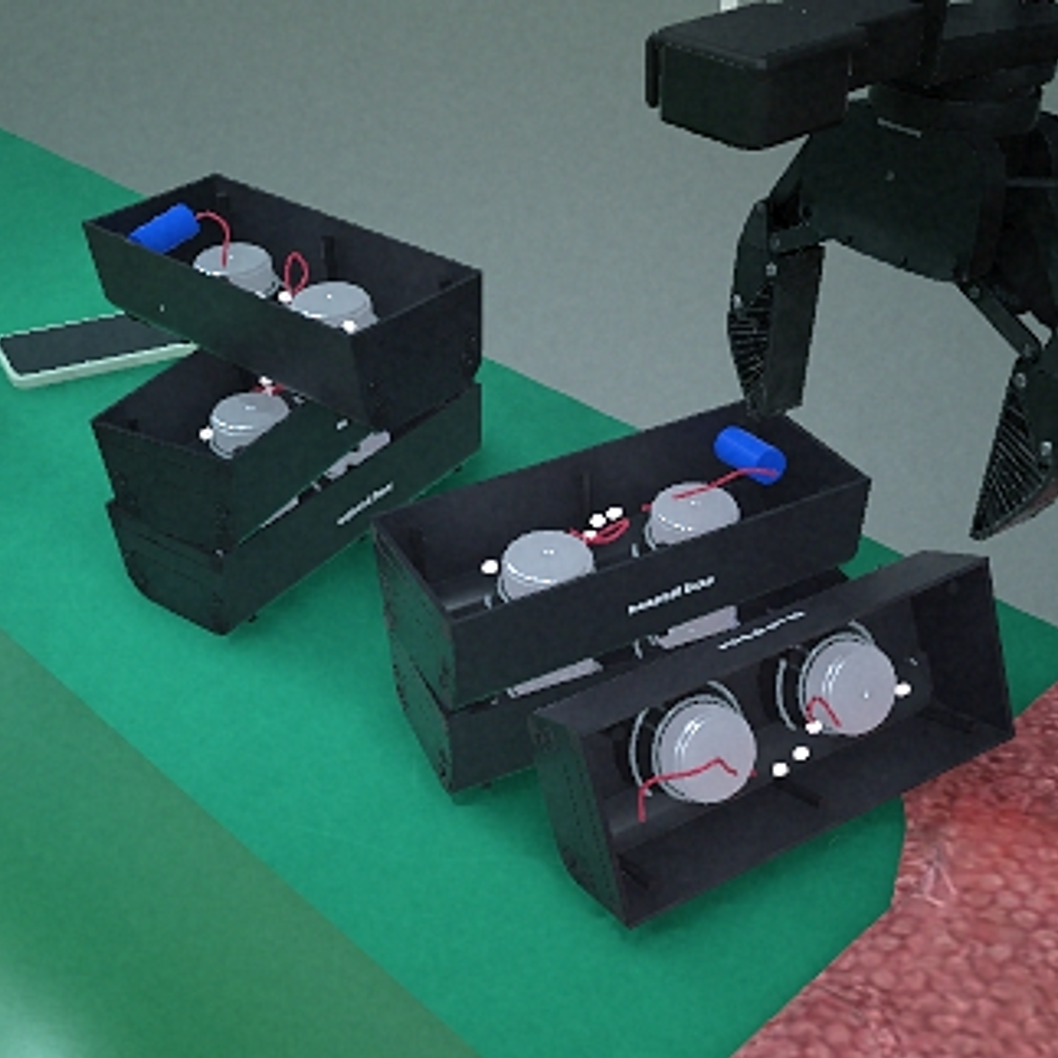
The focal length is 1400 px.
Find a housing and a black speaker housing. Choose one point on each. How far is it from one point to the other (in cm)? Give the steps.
Housing: pixel (614, 545), depth ≈ 69.4 cm
Black speaker housing: pixel (886, 666), depth ≈ 65.0 cm
Difference in the image plane ≈ 13.7 cm
Depth difference = 69.4 - 65.0 = 4.4 cm
Total distance = √(difference in the image plane² + depth difference²) = √(13.7² + 4.4²) = 14.4 cm
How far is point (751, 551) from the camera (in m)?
0.65
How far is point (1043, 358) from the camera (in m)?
0.46
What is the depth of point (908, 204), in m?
0.47
